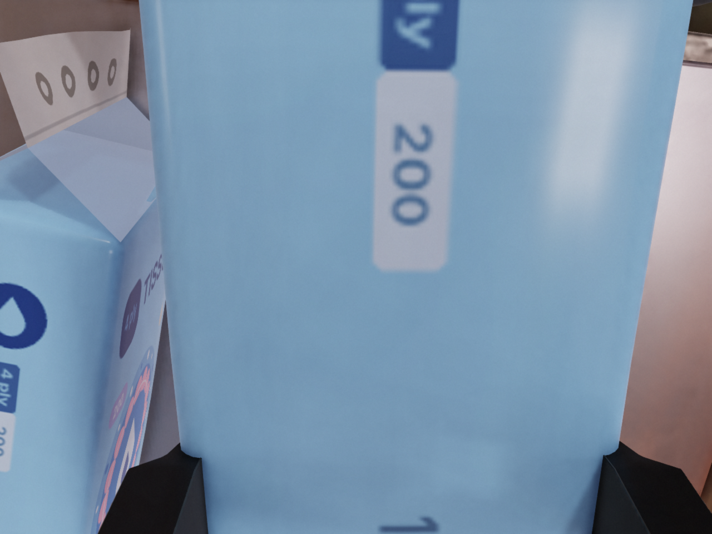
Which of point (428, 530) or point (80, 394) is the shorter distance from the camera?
Point (428, 530)
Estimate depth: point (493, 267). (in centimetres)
Around 11.6 cm
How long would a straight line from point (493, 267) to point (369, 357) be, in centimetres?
Around 2.6 cm
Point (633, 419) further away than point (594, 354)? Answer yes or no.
Yes
